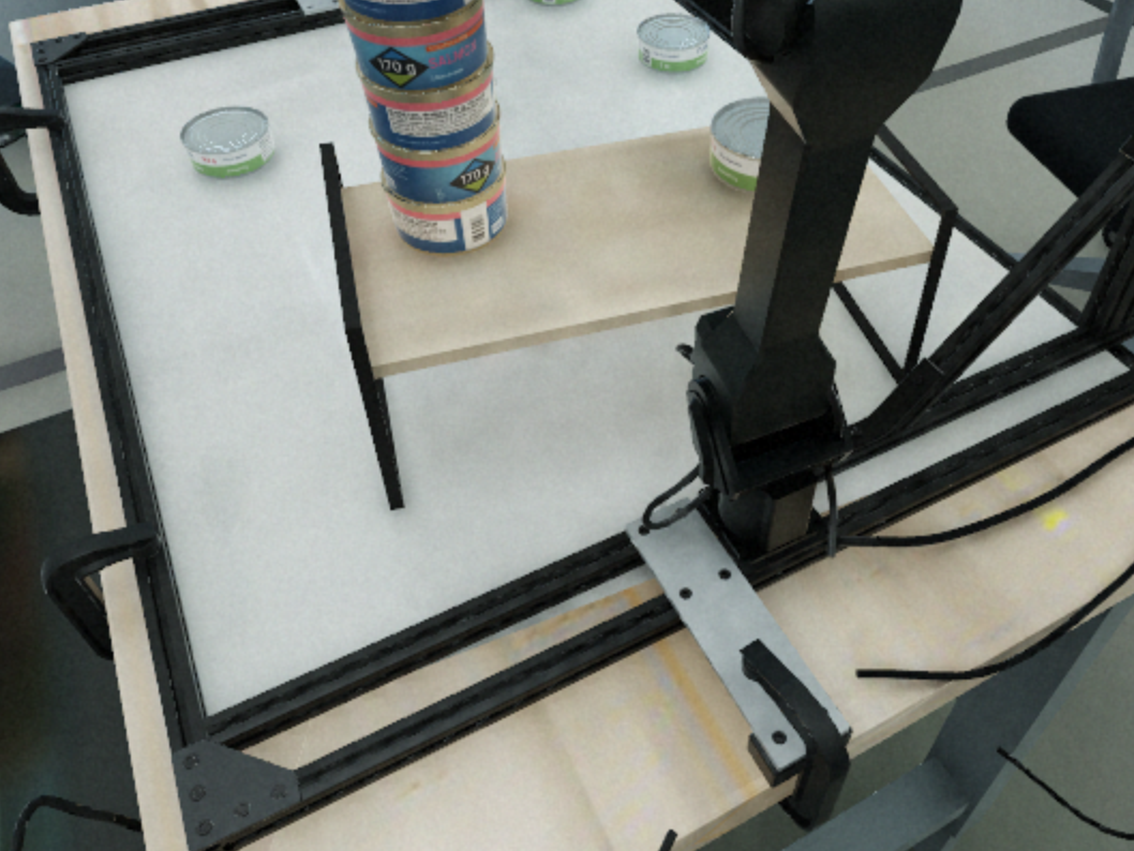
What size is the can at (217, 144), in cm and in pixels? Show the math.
Real size ≈ 8.2 cm
Endpoints: (186, 153), (269, 132)
Size in the image = √((269 − 186)² + (153 − 132)²) = 86 px
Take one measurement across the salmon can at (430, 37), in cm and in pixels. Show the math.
Real size ≈ 7.9 cm
Endpoints: (351, 44), (486, 33)
Size in the image = √((486 − 351)² + (44 − 33)²) = 135 px
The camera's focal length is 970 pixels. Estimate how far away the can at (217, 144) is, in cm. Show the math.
Depth = focal length × real size ÷ size in the image = 970 × 8.2 ÷ 86 = 92.5 cm
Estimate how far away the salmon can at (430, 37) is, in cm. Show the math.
Depth = focal length × real size ÷ size in the image = 970 × 7.9 ÷ 135 = 56.8 cm
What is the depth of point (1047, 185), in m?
2.322
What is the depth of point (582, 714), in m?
0.590
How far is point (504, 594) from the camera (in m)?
0.626
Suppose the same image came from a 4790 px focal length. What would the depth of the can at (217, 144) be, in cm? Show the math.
Depth = focal length × real size ÷ size in the image = 4790 × 8.2 ÷ 86 = 456.7 cm
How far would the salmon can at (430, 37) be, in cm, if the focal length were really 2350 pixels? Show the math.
Depth = focal length × real size ÷ size in the image = 2350 × 7.9 ÷ 135 = 137.5 cm
